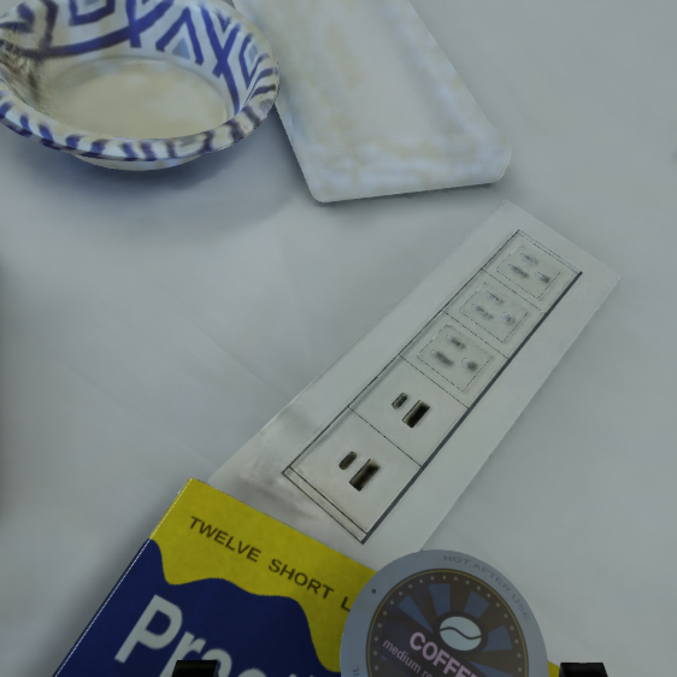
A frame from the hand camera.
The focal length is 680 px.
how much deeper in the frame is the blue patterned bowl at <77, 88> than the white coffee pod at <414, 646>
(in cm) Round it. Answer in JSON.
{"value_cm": 22}
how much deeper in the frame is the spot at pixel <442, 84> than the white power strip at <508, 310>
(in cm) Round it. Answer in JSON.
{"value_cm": 7}
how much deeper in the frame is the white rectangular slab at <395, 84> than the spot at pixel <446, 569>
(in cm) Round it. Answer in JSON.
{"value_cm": 23}
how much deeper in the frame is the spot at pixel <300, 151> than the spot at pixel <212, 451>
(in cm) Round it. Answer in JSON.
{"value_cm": 9}
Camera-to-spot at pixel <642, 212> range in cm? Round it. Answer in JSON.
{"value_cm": 41}
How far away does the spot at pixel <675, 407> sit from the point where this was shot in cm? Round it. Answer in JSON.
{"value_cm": 33}
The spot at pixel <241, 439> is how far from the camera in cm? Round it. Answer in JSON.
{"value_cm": 28}
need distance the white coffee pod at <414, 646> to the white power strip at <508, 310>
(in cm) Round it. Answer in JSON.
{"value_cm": 21}
